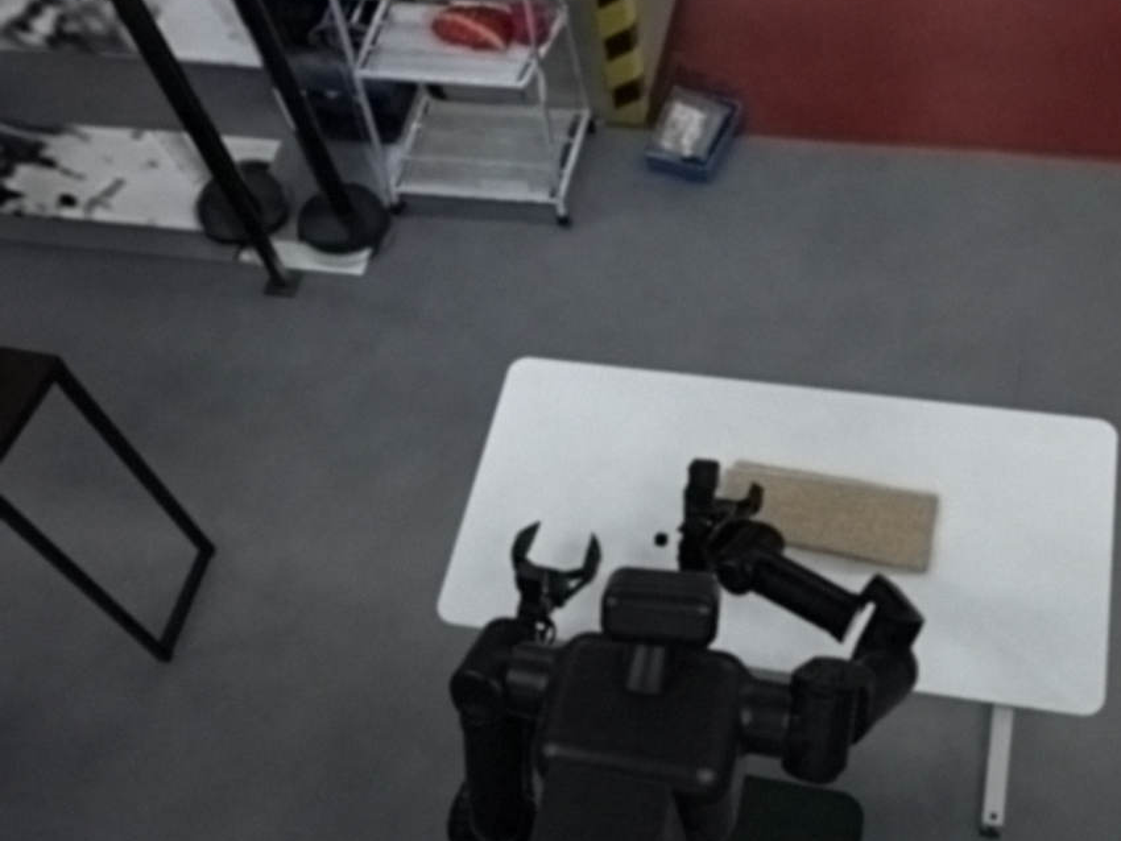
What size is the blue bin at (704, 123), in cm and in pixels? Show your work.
True size ≈ 25.5 cm
Edges: (671, 175), (710, 96)
Size in the image = sqrt((710 - 671)^2 + (175 - 96)^2) = 88 px
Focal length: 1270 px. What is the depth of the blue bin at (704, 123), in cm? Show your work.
Depth = focal length * true size / size in the image = 1270 * 25.5 / 88 = 368.0 cm
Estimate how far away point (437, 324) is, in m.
3.682
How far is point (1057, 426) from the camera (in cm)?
240.3
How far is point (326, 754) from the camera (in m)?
3.085
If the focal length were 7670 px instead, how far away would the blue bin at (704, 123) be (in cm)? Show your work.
Depth = focal length * true size / size in the image = 7670 * 25.5 / 88 = 2222.6 cm
